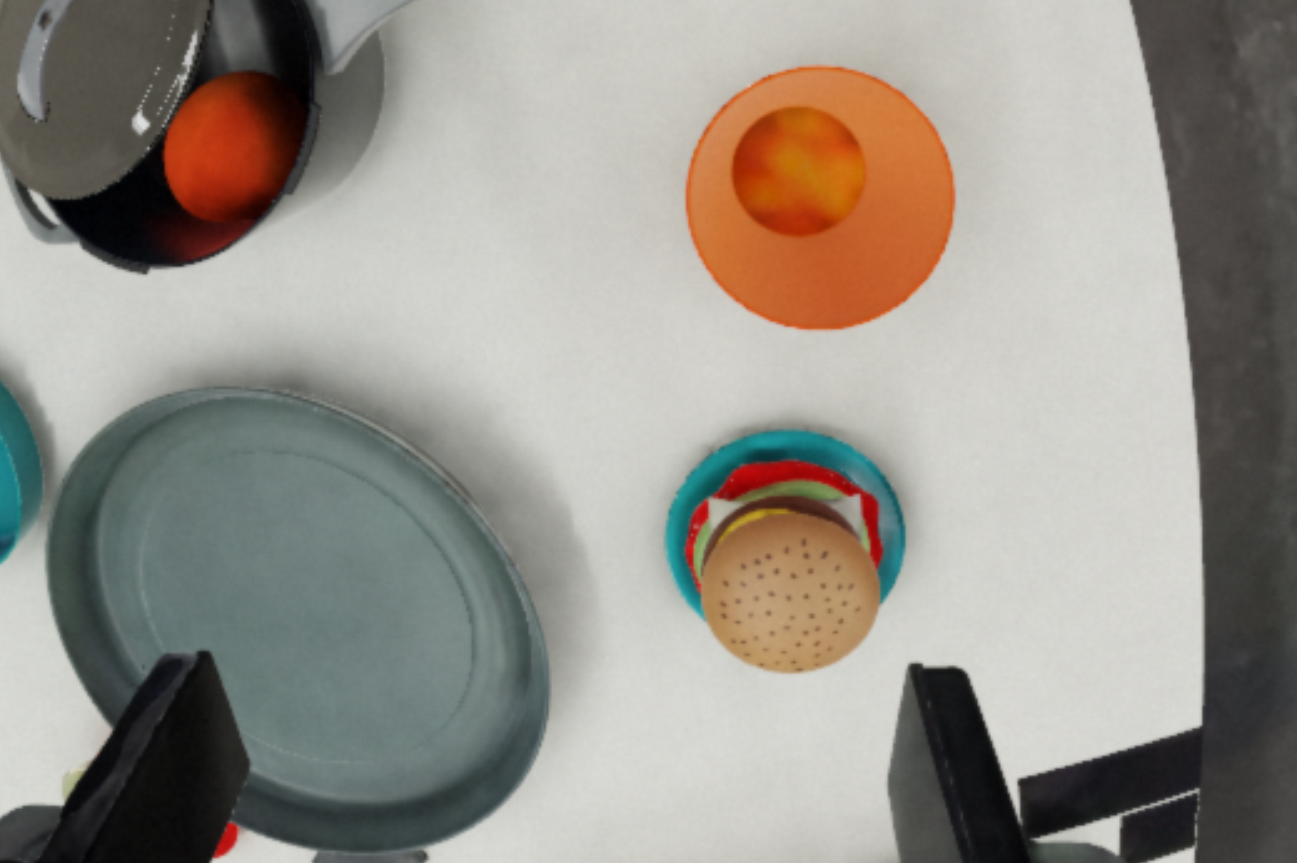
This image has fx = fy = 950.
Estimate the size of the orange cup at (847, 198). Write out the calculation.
Real size ≈ 7.9 cm
Endpoints: (686, 198), (955, 198)
Apparent size = 955 - 686 = 269 px
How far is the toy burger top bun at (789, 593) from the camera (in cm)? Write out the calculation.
Real size ≈ 6.5 cm
Endpoints: (701, 593), (880, 593)
Apparent size = 880 - 701 = 179 px
Distance from the camera = focal length * real size / apparent size = 950 * 6.5 / 179 = 34.5 cm
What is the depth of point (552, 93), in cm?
31.9
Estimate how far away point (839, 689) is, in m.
0.432
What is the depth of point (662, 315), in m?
0.356
